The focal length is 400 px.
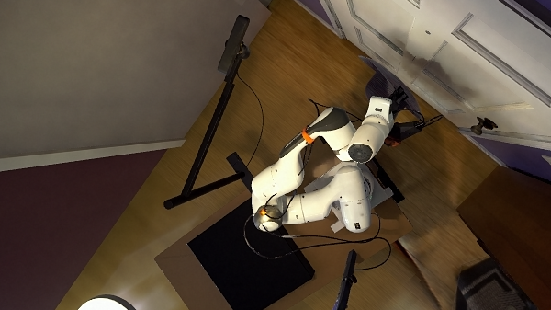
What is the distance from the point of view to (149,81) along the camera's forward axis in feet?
6.837

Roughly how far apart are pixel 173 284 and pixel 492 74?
183.6 cm

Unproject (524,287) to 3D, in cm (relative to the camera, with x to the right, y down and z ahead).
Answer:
(85.7, 45.5, 132.6)

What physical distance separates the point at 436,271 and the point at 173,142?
78.61 inches

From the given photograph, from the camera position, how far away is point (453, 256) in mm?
2576

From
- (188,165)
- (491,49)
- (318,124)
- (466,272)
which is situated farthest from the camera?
(188,165)

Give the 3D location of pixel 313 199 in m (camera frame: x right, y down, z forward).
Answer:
(0.142, 0.163, 1.471)

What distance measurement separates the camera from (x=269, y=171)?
4.382 feet

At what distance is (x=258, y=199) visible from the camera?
1.412 m

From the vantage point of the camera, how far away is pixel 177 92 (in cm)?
242.0

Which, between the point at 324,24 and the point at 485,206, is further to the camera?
the point at 324,24

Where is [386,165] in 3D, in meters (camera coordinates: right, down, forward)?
(0.740, 0.068, 2.639)

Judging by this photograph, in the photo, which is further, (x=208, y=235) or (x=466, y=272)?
(x=466, y=272)

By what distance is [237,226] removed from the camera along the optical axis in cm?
193.8

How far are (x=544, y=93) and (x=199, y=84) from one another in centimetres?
204.6

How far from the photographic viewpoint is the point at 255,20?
2615 mm

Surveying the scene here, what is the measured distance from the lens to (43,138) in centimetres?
172.6

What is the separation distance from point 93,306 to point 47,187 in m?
1.728

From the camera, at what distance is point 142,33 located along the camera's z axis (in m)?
1.779

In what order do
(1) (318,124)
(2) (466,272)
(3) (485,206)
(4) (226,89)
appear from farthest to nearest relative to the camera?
(2) (466,272)
(3) (485,206)
(4) (226,89)
(1) (318,124)

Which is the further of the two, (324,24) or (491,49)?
(324,24)

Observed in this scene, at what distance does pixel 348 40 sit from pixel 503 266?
1.661m

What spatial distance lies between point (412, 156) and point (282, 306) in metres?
1.287
